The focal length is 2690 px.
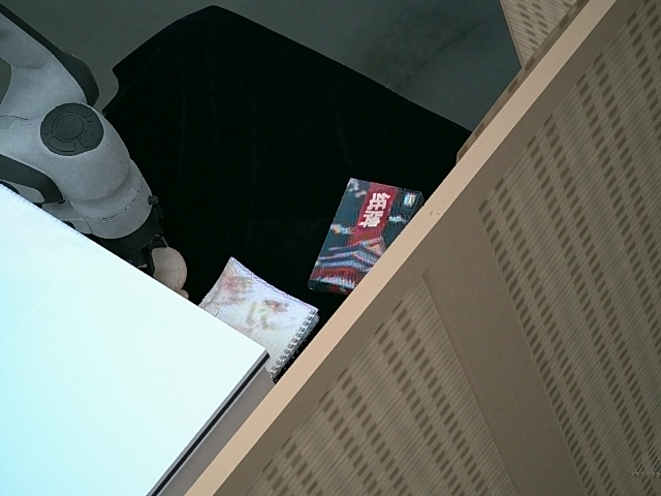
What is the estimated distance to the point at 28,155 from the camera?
3.053 m

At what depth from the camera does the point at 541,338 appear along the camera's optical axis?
2457 mm

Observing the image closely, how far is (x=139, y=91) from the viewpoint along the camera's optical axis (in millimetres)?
3487

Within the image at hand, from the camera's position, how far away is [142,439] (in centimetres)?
254.3

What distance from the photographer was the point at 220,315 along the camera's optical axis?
327.4 centimetres

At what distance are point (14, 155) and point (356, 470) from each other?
95.6cm

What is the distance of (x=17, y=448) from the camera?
2.572 meters

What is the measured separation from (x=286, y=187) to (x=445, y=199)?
123.9 centimetres

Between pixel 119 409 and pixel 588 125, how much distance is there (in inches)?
21.59

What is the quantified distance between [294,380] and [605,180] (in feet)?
1.535

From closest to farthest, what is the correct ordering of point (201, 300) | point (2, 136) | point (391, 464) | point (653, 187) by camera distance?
point (391, 464) → point (653, 187) → point (2, 136) → point (201, 300)

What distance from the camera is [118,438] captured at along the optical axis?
2550 mm

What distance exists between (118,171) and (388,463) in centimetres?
87.7

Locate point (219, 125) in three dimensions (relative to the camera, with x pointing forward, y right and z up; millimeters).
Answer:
(3428, -142, 156)

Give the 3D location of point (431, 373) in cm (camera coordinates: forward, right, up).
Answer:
(226.1, 8.5, -10.6)

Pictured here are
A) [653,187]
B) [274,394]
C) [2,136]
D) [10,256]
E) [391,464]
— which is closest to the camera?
[274,394]

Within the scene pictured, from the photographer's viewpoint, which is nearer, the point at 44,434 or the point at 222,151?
the point at 44,434

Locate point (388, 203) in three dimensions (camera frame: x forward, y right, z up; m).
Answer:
(3.283, 0.071, 0.055)

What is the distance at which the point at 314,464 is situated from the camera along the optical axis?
217.5 centimetres

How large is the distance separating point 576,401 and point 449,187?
1.696 ft

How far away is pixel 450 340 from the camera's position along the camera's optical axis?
225.8cm

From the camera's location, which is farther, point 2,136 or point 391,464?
point 2,136

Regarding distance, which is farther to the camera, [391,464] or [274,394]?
[391,464]
